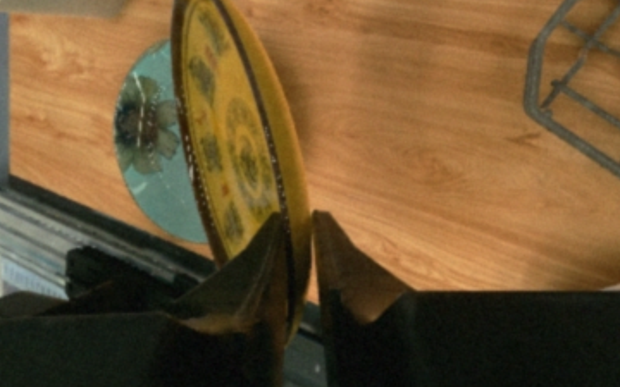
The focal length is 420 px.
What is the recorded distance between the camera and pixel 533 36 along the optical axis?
307mm

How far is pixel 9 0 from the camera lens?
338 millimetres

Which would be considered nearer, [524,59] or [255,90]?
[255,90]

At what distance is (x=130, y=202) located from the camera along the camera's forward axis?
495mm

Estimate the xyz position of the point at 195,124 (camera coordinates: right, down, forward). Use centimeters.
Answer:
(-6.4, -3.8, 23.3)

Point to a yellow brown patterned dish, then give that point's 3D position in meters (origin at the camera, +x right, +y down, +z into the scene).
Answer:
(236, 167), at (-0.036, -0.013, 0.203)

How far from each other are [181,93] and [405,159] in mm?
203

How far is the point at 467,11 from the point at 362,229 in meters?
0.197

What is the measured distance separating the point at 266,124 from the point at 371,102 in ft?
0.875

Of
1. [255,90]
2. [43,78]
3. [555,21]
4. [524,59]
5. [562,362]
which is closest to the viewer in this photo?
[562,362]

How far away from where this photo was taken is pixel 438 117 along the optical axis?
34.4 cm

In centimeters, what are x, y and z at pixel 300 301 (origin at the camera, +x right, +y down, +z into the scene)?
(-0.3, 3.3, 12.9)

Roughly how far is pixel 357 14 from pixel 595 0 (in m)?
0.168

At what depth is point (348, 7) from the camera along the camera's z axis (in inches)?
13.91

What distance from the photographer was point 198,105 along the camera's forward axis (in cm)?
22.4

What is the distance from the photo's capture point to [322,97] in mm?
378

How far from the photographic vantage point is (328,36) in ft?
1.198

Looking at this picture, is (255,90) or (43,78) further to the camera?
(43,78)
